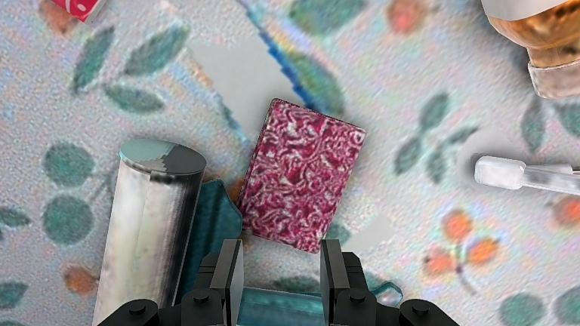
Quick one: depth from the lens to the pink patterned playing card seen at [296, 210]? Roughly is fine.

32 cm.

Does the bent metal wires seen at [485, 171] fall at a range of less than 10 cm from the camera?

No.

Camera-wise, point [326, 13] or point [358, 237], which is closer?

Point [326, 13].

